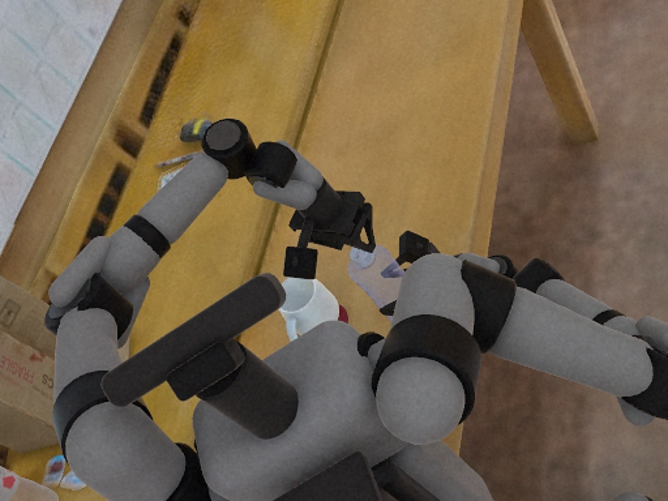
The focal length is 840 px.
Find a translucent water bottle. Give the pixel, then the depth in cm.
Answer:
(386,283), 126.3 cm

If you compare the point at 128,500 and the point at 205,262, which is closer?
the point at 128,500

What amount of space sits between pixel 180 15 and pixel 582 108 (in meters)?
1.124

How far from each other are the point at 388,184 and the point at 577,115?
3.072 feet

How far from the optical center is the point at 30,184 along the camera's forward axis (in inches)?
71.32

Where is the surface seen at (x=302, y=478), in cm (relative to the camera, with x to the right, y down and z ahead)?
(-3.1, 22.3, 82.1)

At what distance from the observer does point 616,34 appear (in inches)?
102.01

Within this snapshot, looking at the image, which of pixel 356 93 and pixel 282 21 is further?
pixel 282 21

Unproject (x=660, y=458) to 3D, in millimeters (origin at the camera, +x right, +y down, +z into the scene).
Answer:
(720, 459, 1847)

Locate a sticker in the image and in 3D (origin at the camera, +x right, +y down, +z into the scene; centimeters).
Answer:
[55,474], at (-52.4, 42.1, 157.6)

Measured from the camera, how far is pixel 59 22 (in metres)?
1.914

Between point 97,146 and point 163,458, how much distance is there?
1.355 meters

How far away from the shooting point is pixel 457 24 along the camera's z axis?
179.3 cm

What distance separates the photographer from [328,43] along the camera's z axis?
197.4 centimetres

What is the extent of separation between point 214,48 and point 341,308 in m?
0.929

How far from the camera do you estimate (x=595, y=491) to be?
1878 millimetres

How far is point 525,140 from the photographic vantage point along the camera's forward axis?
2.543 m

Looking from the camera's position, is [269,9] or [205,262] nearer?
[205,262]

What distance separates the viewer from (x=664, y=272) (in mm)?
2082
